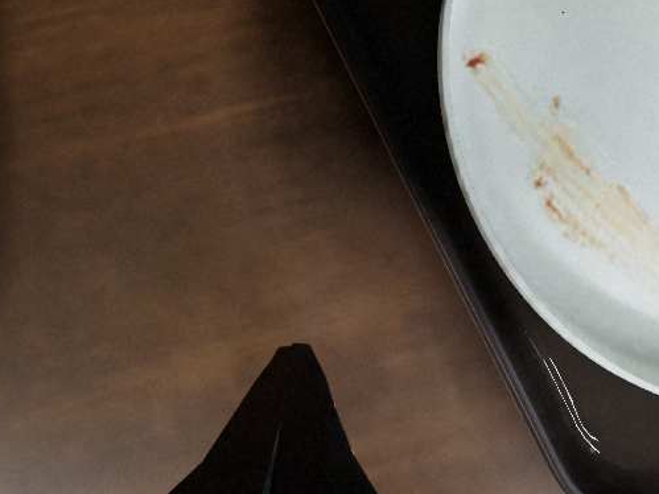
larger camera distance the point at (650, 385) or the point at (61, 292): point at (61, 292)
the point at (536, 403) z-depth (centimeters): 18.4
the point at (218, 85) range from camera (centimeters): 18.4
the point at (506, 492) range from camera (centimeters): 19.9
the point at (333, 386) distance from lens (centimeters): 19.1
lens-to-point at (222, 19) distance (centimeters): 18.4
